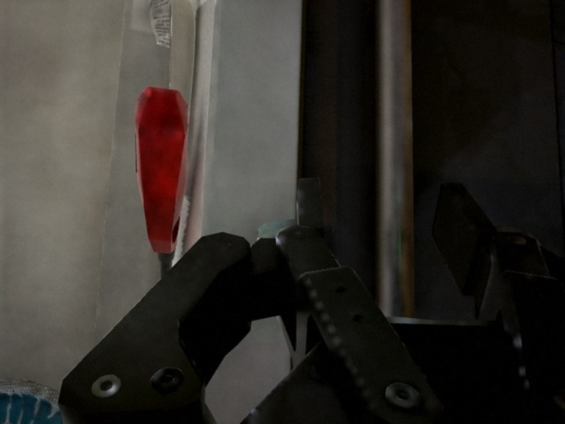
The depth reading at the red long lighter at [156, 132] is 22.5 centimetres.
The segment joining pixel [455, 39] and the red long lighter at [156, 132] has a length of 16.3 centimetres.
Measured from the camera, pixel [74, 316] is 76.8 centimetres away.
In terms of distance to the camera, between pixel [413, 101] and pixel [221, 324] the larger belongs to pixel [413, 101].
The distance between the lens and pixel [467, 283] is 13.8 centimetres.
